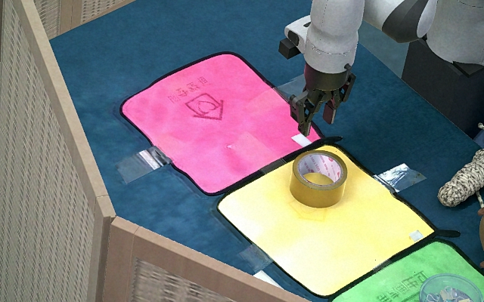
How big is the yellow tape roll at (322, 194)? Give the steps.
Physical span ≈ 11.1 cm
Edge pixels: (313, 207), (323, 150)
Span in the image = √((323 - 313)² + (207 - 150)²) = 58 px
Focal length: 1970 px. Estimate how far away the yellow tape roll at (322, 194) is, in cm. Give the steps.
Depth = focal length · physical span / span in the image = 1970 · 11.1 / 58 = 377.0 cm
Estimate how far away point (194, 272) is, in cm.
218.2
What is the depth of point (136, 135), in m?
3.637
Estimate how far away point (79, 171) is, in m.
2.281
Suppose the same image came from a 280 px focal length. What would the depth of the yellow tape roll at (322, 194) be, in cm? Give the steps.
Depth = focal length · physical span / span in the image = 280 · 11.1 / 58 = 53.6 cm
